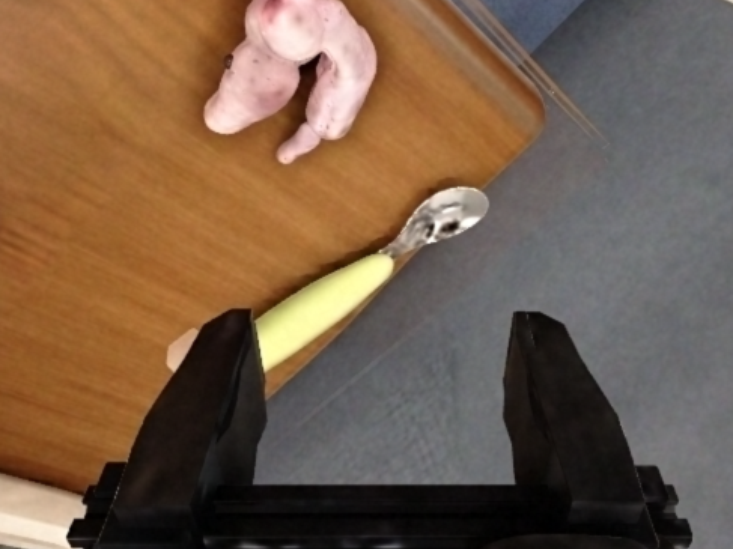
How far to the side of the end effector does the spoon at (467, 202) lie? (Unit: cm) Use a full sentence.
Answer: To be in line with the spoon, the fingertips should slide 3.4 cm right.
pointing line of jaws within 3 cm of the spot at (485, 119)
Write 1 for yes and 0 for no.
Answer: 0
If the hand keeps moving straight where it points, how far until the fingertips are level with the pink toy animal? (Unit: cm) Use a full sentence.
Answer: Along the gripper's pointing direction, the pink toy animal lies ahead of the fingertips by 9.4 cm.
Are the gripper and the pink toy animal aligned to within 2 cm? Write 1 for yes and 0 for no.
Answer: 0
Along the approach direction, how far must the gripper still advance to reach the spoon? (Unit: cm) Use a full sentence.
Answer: The approach-axis offset between the TCP and the spoon is 13.4 cm.
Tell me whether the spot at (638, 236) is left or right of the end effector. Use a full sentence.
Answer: The lateral correction needed for the spot at (638, 236) is to the right.
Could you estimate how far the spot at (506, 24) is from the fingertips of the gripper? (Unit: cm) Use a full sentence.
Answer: From the end effector fingertips to the spot at (506, 24) it is 36.5 cm.
